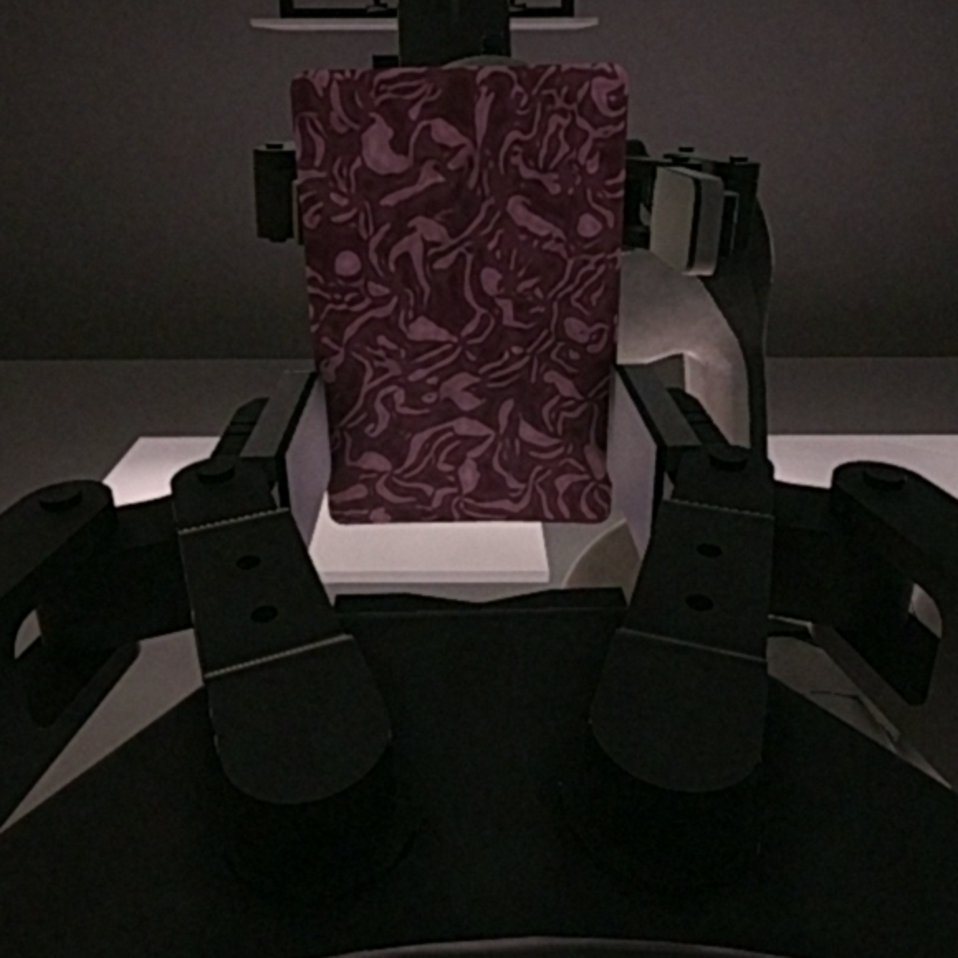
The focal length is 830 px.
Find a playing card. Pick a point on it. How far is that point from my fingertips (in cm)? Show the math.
Where the fingertips would meet: at (467, 422), depth ≈ 15.5 cm
Playing card: at (490, 315), depth ≈ 15.1 cm
Ahead = object depth - fingertip depth = 15.1 - 15.5 = -0.4 cm
Right of the fingertips ≈ 0.4 cm
Down from the fingertips ≈ -2.0 cm
Distance = √(ahead² + right² + down²) = √((-0.4)² + 0.4² + (-2.0)²) = 2.1 cm
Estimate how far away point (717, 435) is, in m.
0.131
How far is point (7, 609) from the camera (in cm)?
8.9
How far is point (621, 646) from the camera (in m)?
0.067
